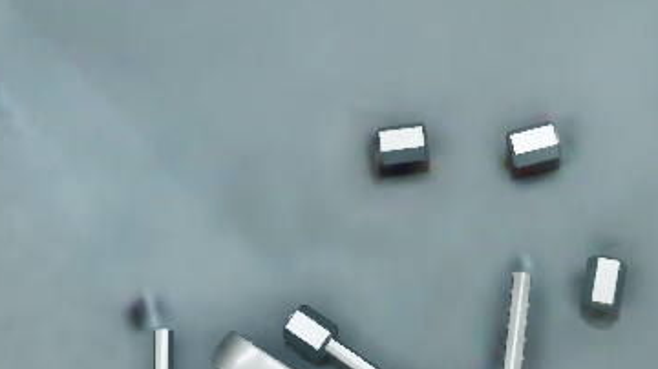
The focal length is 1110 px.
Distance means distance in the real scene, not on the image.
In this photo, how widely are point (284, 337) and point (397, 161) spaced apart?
0.059 meters

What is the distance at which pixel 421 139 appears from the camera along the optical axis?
31.4 centimetres

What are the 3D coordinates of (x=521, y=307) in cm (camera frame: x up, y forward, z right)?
(-3.4, 29.9, 5.2)

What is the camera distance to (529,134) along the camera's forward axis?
30.9 centimetres

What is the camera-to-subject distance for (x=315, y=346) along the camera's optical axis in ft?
1.004

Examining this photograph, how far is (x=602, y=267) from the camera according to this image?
0.976 feet

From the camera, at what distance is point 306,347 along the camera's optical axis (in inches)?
12.17

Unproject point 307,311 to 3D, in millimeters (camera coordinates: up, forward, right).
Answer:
(-35, 311, -6)

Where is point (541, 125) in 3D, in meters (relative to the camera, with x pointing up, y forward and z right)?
(0.017, 0.312, 0.060)

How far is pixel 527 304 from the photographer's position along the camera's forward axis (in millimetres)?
299

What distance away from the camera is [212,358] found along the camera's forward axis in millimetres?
308

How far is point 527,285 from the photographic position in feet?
0.986

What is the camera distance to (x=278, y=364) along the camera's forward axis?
30.3 cm
